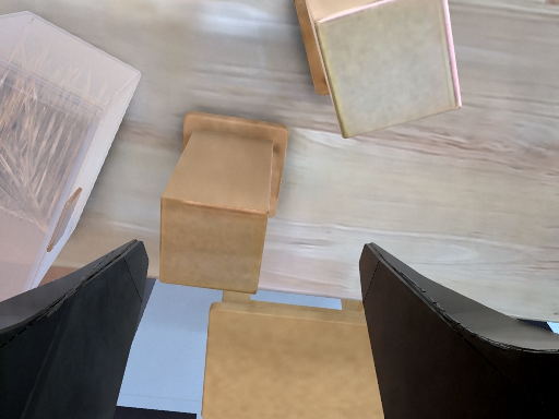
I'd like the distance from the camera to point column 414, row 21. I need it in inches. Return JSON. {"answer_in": 6.2}
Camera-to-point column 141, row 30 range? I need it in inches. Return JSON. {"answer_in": 9.4}
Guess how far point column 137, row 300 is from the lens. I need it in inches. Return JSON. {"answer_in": 5.5}
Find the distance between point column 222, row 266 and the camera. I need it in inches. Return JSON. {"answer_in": 8.0}
